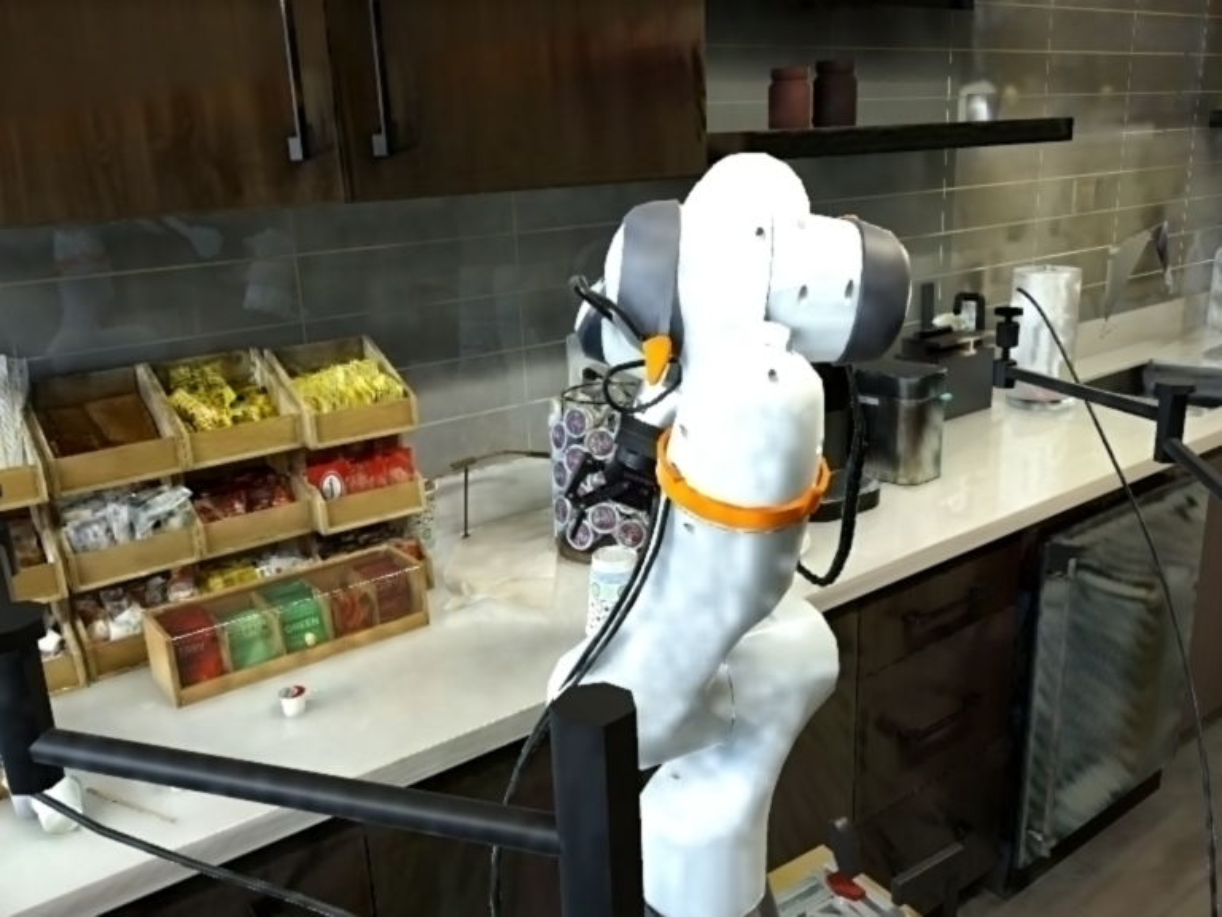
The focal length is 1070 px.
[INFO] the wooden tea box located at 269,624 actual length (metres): 0.37
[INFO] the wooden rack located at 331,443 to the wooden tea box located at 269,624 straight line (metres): 0.28
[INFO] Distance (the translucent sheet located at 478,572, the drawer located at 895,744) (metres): 0.79
